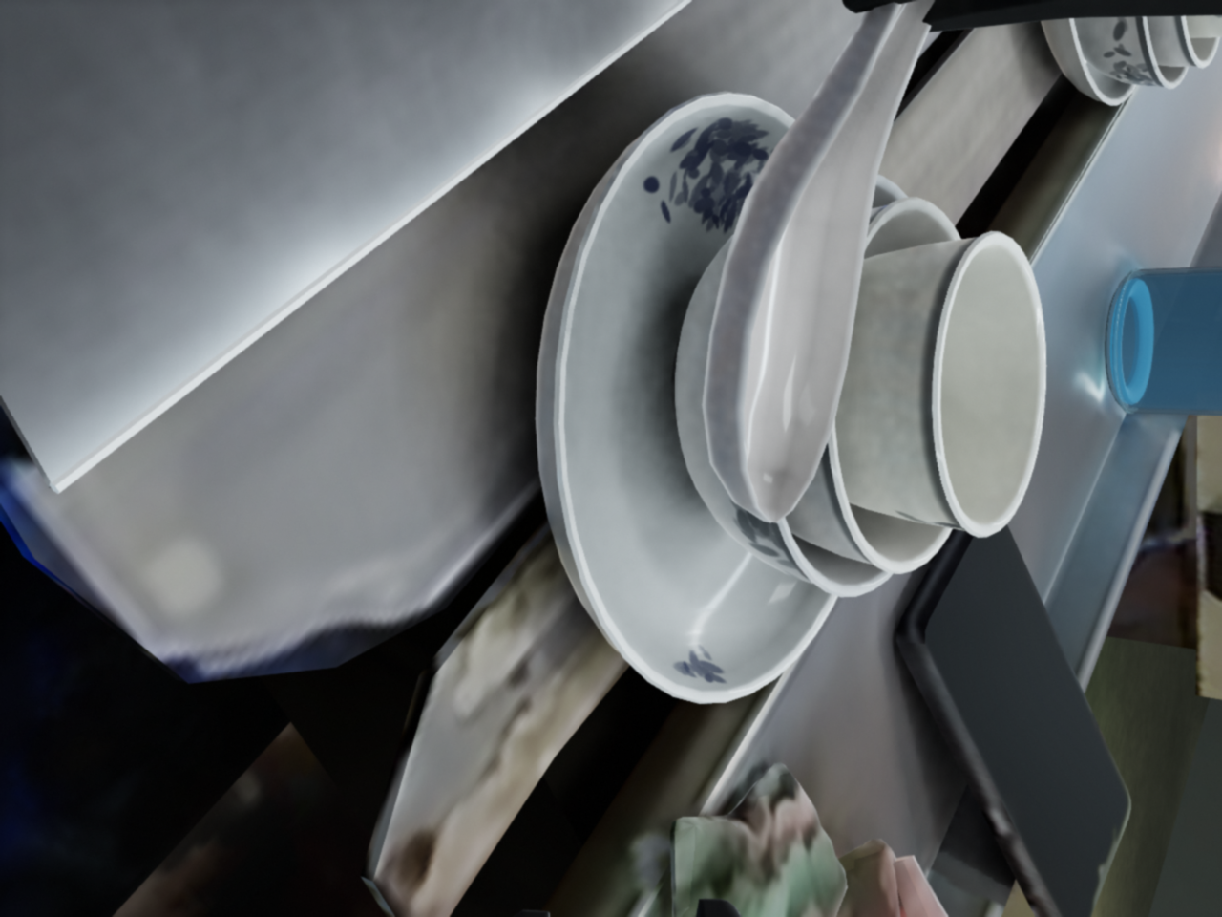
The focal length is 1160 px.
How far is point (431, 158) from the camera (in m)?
0.193
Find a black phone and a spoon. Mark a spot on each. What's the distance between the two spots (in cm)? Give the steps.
Black phone: pixel (1040, 729), depth ≈ 41.8 cm
Spoon: pixel (789, 315), depth ≈ 22.6 cm
Offset across the image ≈ 17.4 cm
Depth offset = 41.8 - 22.6 = 19.2 cm
Distance = √(offset across the image² + depth offset²) = √(17.4² + 19.2²) = 25.9 cm
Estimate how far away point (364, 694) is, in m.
0.352
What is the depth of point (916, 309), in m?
0.258
